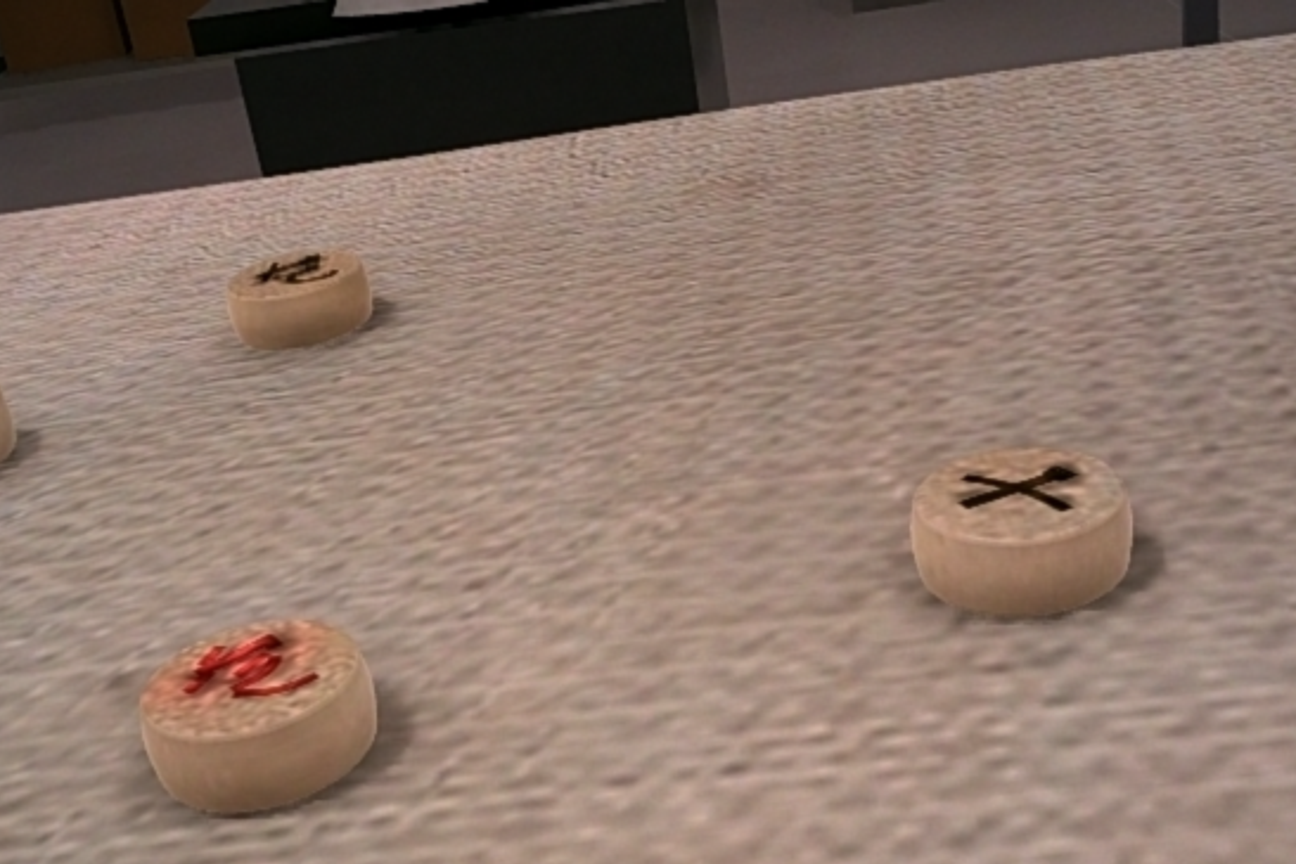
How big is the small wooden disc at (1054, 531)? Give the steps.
Real size ~ 2.5 cm
Opposite edges: (912, 531), (1132, 531)
Apparent size = 1132 - 912 = 220 px
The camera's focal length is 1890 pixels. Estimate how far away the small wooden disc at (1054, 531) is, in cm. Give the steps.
Depth = focal length * real size / apparent size = 1890 * 2.5 / 220 = 21.5 cm
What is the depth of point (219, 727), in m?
0.20
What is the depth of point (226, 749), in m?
0.20
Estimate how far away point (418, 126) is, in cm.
58.7
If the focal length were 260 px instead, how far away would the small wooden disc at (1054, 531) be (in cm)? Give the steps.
Depth = focal length * real size / apparent size = 260 * 2.5 / 220 = 3.0 cm
